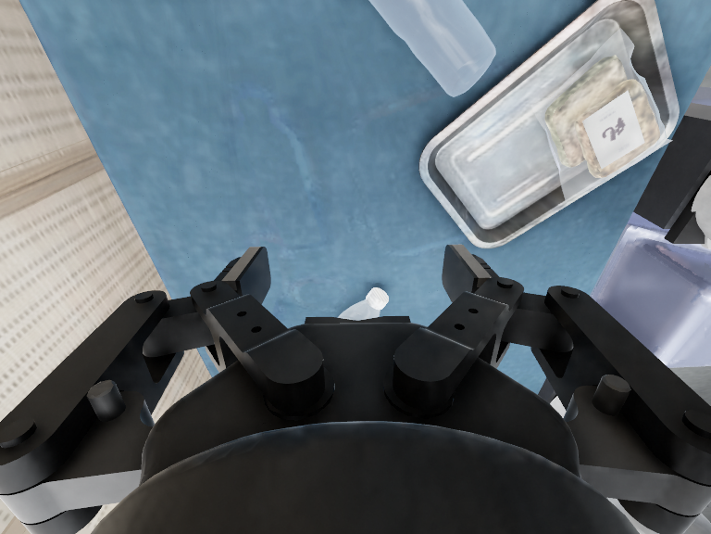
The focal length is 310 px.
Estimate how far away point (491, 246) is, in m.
0.436
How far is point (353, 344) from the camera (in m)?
0.079
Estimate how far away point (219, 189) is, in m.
0.402
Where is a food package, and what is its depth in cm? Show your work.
Position in the image: (601, 103)
Edges: (573, 74), (624, 169)
Apparent span = sqrt((624 - 573)^2 + (169 - 74)^2) = 108 px
True span ≈ 11.7 cm
Depth = focal length * true span / apparent span = 310 * 11.7 / 108 = 33.6 cm
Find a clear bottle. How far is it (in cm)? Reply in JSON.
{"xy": [434, 44], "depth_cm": 27.3}
